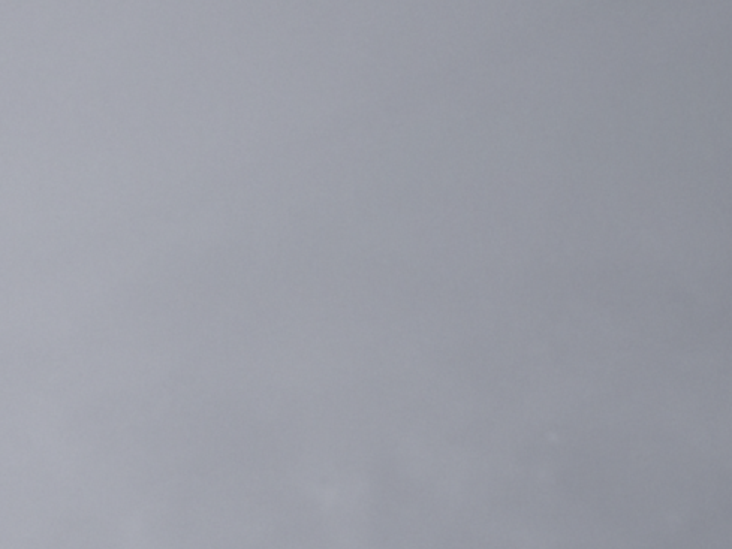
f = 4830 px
does the spot at (425, 138) exceed 16 inches in distance from the camera
(Y/N)
Answer: Y.
Need depth of the spot at (464, 347) from the camera.
Answer: 22.6 inches.
what depth is the spot at (526, 169) at
Answer: 23.6 inches.
How far is the spot at (554, 302) from where the picture was taken?
Answer: 22.9 inches.
Estimate, in the real 3D scene, the distance from the spot at (110, 0) to the spot at (526, 169).
Answer: 2.3 inches.
The spot at (360, 406) from the spot at (499, 373), distance?
Answer: 0.7 inches.
